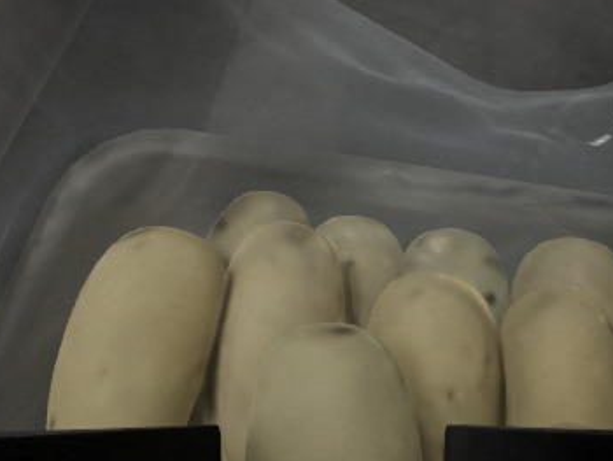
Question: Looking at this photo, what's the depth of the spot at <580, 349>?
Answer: Approximately 4.3 in.

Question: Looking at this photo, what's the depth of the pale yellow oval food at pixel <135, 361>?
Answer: Approximately 4.5 in.

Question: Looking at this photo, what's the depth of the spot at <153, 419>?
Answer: Approximately 4.4 in.

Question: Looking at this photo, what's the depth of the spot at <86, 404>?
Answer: Approximately 4.4 in.

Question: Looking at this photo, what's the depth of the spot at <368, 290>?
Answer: Approximately 5.5 in.

